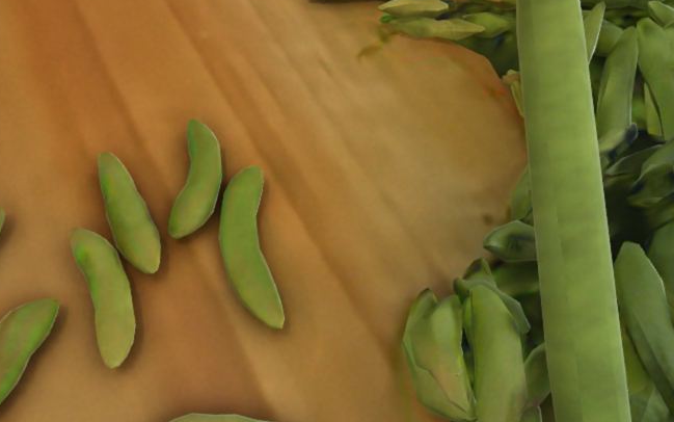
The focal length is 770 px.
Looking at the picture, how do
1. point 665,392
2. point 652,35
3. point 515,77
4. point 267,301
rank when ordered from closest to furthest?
1. point 665,392
2. point 267,301
3. point 652,35
4. point 515,77

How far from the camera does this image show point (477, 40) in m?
0.311

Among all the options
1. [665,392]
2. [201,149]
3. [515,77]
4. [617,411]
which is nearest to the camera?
[617,411]

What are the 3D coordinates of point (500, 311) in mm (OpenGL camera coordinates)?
(43, -26, -203)

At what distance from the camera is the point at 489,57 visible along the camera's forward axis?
30.9 centimetres

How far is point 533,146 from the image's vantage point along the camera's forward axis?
0.140 metres

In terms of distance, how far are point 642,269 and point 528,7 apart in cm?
8.7

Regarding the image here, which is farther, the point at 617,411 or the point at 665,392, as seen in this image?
the point at 665,392

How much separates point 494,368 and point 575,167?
7.5 cm

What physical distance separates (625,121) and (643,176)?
0.037 meters

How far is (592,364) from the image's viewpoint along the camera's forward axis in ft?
0.426

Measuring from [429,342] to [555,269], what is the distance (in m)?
0.076

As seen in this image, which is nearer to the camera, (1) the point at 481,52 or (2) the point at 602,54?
(2) the point at 602,54

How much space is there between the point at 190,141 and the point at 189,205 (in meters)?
0.028

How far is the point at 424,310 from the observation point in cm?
22.1

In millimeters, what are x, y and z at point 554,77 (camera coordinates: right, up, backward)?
(38, 23, -137)

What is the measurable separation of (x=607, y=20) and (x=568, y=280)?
19.5 centimetres

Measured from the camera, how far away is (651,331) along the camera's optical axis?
0.622ft

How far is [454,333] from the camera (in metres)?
0.209

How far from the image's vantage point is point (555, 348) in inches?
5.31

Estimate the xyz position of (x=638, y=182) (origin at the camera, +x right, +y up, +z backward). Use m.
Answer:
(0.088, 0.008, -0.228)

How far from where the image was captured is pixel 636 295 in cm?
19.3

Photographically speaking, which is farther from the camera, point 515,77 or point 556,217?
point 515,77
